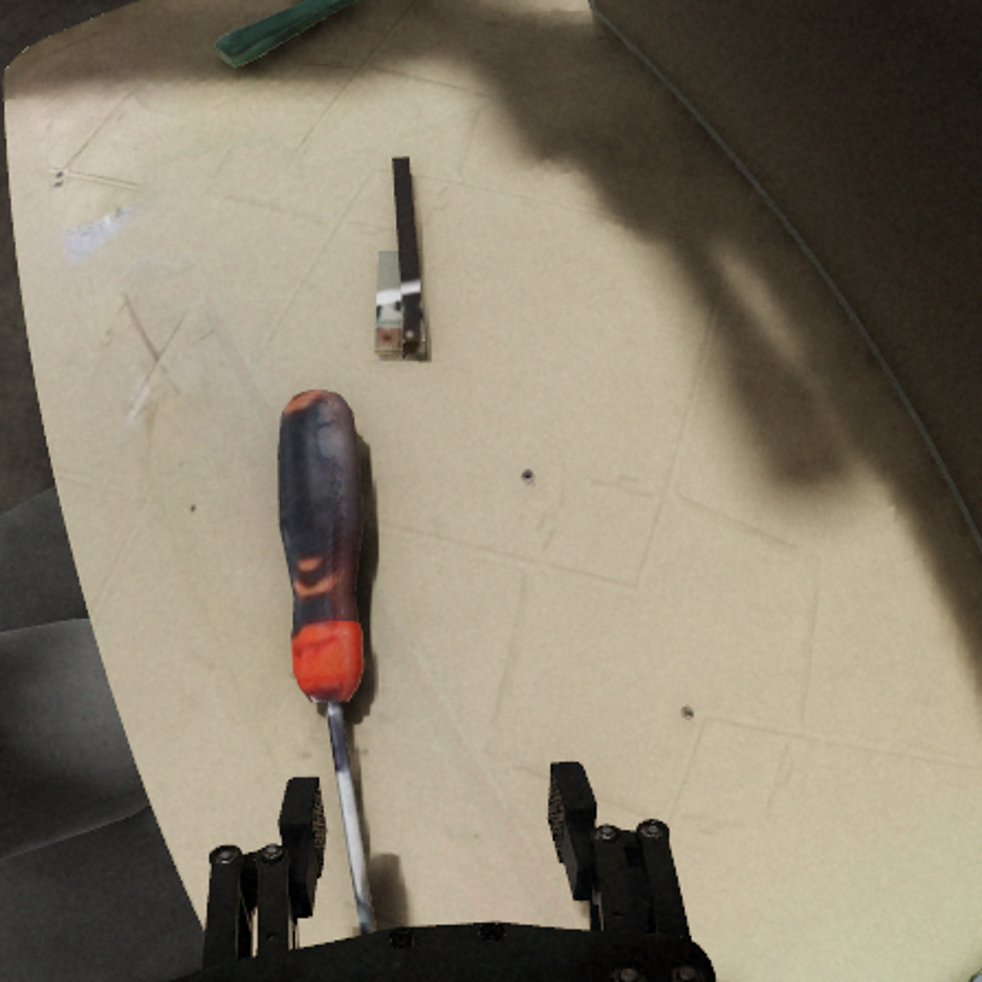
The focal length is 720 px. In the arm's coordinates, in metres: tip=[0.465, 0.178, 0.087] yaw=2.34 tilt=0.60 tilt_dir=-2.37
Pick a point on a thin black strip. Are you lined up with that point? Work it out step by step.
Thin black strip: pixel (395, 309)
Going straight down, the gripper lands at: (433, 789)
Gap right in the image ≈ -0.004 m
Gap up in the image ≈ 0.178 m
Image right, in the arm's axes = (cos(yaw), sin(yaw)) = (cos(2.34), sin(2.34)) = (-0.696, 0.718)
Image up, in the arm's axes = (-sin(yaw), cos(yaw)) = (-0.718, -0.696)
Move = gap right × image right + gap up × image up = -0.004 × (-0.696, 0.718) + 0.178 × (-0.718, -0.696) = (-0.125, -0.127) m
Target = tip + move = (0.465, 0.178) + (-0.125, -0.127) = (0.340, 0.051) m
Distance to move = √((-0.125)² + (-0.127)²) = 0.178 m
Lined up (within 0.02 m)? 0.178 ≥ 0.02, so no
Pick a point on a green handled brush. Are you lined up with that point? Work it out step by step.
Green handled brush: pixel (258, 31)
Going straight down, the gripper lands at: (433, 789)
Gap right in the image ≈ -0.072 m
Gap up in the image ≈ 0.372 m
Image right, in the arm's axes = (cos(yaw), sin(yaw)) = (cos(2.34), sin(2.34)) = (-0.696, 0.718)
Image up, in the arm's axes = (-sin(yaw), cos(yaw)) = (-0.718, -0.696)
Move = gap right × image right + gap up × image up = -0.072 × (-0.696, 0.718) + 0.372 × (-0.718, -0.696) = (-0.217, -0.311) m
Target = tip + move = (0.465, 0.178) + (-0.217, -0.311) = (0.248, -0.133) m
Distance to move = √((-0.217)² + (-0.311)²) = 0.379 m
Lined up (within 0.02 m)? 0.379 ≥ 0.02, so no
